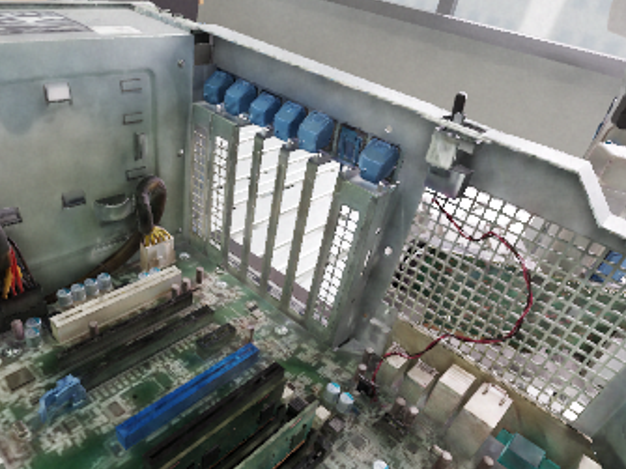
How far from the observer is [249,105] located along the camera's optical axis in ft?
0.95

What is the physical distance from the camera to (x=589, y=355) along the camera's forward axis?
0.691 feet

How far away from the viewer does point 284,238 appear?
43.1 cm

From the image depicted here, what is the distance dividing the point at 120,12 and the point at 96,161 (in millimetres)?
104

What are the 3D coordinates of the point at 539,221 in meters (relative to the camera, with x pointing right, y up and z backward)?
(0.216, 0.008, -0.470)

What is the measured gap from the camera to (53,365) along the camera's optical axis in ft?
0.77

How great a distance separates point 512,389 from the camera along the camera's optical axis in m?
0.24

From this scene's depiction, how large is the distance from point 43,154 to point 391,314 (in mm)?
214

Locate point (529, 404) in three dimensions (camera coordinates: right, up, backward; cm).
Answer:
(10.8, -8.7, -23.4)

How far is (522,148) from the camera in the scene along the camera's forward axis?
193 millimetres

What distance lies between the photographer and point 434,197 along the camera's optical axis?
23.6 centimetres

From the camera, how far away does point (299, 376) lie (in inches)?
10.29

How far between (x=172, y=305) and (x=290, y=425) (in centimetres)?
12.2

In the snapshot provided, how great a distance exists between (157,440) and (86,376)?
0.163 feet

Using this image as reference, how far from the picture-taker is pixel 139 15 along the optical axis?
0.30 metres

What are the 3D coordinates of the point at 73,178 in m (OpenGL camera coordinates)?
(-0.141, 0.031, -0.263)
